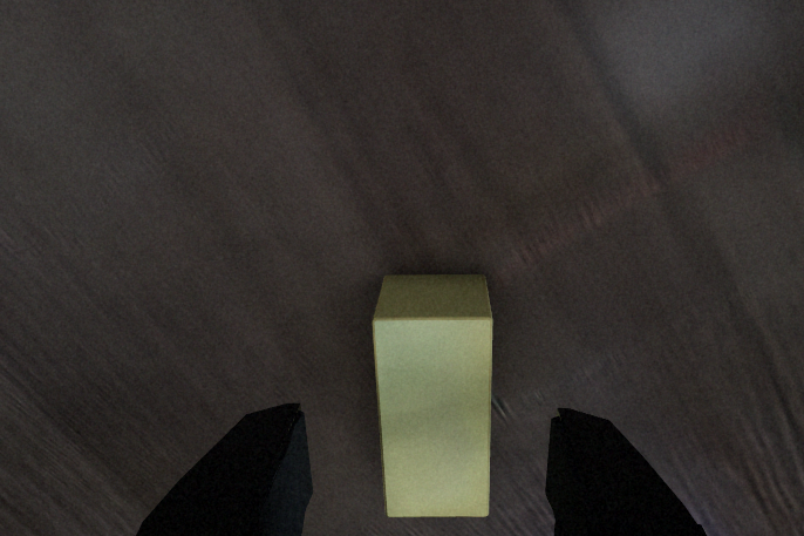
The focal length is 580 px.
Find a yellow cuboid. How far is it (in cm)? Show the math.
Position in the image: (420, 418)
Edges: (431, 274), (431, 517)
Size in pixels = 517 − 274 = 243 px
Actual size ≈ 6.6 cm
Distance = focal length × actual size / size in pixels = 580 × 6.6 / 243 = 15.8 cm
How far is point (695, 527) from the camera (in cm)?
8.7
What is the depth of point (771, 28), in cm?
13.8
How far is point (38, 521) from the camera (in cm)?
19.8
